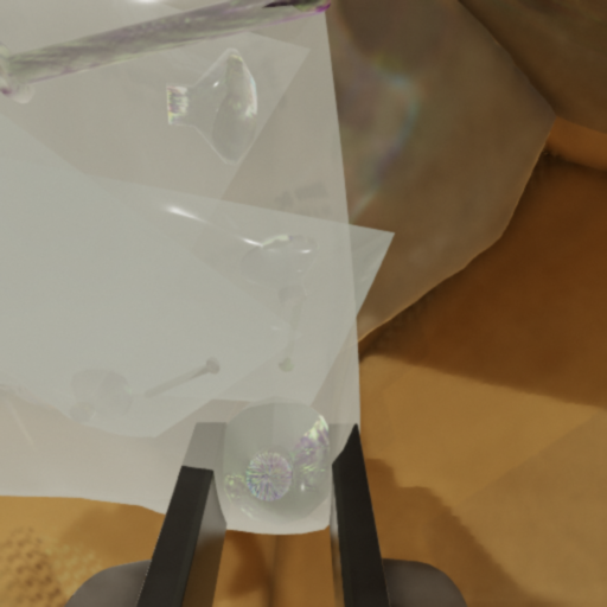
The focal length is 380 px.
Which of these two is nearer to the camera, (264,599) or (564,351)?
(564,351)

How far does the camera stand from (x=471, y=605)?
0.126 metres

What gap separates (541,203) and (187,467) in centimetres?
19.5

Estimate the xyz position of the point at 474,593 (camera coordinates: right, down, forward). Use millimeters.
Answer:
(58, 97, 126)

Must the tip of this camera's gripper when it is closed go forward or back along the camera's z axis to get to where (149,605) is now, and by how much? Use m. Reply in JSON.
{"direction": "back", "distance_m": 0.036}

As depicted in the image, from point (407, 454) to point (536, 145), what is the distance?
0.470 feet

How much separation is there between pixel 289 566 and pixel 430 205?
20.6 cm

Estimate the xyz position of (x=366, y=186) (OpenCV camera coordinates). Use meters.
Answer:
(0.019, -0.035, 0.114)

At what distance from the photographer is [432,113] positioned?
105 millimetres

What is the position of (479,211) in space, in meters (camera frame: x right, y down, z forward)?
(0.060, -0.031, 0.127)

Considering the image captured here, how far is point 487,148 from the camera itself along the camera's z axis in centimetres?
11.7

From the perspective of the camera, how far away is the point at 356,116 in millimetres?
107

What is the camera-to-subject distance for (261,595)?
0.206 meters

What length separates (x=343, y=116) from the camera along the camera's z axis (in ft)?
0.351

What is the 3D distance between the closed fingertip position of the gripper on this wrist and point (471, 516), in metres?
0.097

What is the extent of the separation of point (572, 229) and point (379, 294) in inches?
3.61

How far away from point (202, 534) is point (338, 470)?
2.7 centimetres

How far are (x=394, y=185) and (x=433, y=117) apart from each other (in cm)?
2.1

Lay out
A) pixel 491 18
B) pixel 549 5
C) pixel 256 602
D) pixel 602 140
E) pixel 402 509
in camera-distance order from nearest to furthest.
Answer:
pixel 549 5
pixel 491 18
pixel 602 140
pixel 402 509
pixel 256 602

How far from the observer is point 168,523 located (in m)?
0.065

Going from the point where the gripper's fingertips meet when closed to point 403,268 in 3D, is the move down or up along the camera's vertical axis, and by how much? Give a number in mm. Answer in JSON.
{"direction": "up", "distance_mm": 48}

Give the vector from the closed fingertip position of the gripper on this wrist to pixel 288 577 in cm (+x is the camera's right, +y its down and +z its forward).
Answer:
(-0.2, 11.5, 11.6)

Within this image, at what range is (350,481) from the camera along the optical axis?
72 mm

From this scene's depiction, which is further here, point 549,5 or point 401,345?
point 401,345

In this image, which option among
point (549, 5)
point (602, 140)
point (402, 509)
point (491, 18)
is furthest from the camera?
point (402, 509)

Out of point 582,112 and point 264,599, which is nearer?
point 582,112

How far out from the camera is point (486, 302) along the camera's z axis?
186 millimetres
